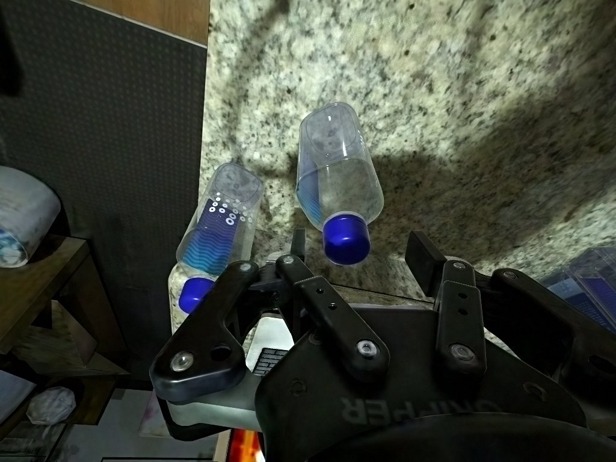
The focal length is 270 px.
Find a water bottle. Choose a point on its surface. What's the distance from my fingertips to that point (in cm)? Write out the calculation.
Where the fingertips would meet: at (355, 238), depth ≈ 17.1 cm
Water bottle: at (343, 149), depth ≈ 20.0 cm
Ahead = object depth - fingertip depth = 20.0 - 17.1 = 2.9 cm
Right of the fingertips ≈ -0.3 cm
Down from the fingertips ≈ -6.6 cm
Total distance = √(ahead² + right² + down²) = √(2.9² + (-0.3)² + (-6.6)²) = 7.2 cm
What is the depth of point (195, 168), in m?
1.312
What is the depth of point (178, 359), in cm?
7.2
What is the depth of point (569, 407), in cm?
6.6
